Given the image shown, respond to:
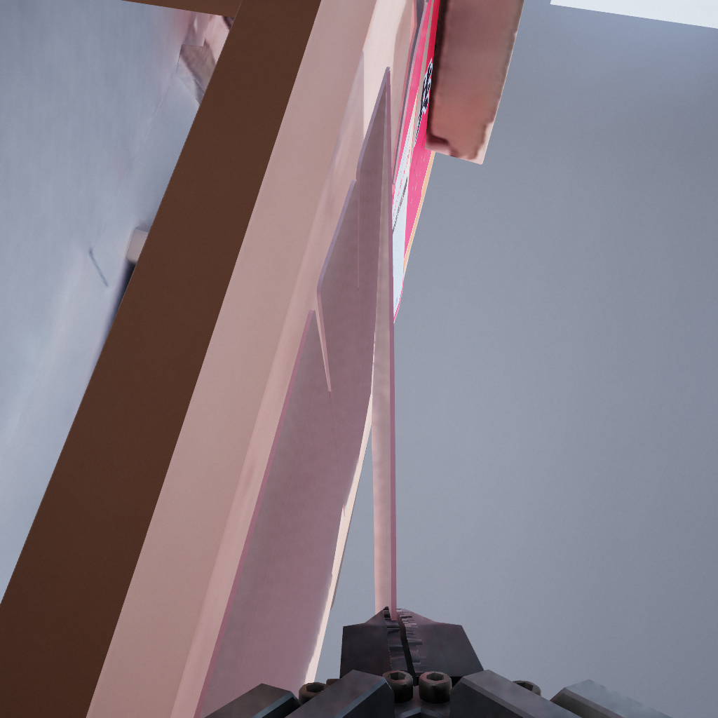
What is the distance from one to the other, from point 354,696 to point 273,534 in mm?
99

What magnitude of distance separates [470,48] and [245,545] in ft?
1.438

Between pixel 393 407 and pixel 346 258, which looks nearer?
pixel 393 407

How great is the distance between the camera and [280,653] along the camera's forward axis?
0.844ft

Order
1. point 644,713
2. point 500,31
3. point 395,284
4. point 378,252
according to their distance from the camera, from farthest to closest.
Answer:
1. point 395,284
2. point 500,31
3. point 378,252
4. point 644,713

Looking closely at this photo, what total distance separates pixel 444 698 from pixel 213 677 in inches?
2.59

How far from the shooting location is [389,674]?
0.098 metres

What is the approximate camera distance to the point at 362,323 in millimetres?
309

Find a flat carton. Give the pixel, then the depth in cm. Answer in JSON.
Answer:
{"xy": [294, 608], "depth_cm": 27.4}

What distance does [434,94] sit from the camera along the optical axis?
0.516 m

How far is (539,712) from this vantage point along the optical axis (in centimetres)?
7.7

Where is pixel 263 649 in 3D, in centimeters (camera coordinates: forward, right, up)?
(20.7, -3.2, -9.9)

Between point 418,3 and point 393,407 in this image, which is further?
point 418,3

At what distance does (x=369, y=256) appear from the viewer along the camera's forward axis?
0.908ft

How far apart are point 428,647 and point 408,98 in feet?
0.865

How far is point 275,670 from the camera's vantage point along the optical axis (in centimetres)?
25.3

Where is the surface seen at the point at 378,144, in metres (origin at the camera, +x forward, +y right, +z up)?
(0.224, 0.007, 0.079)

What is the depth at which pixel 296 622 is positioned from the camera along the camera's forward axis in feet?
0.976
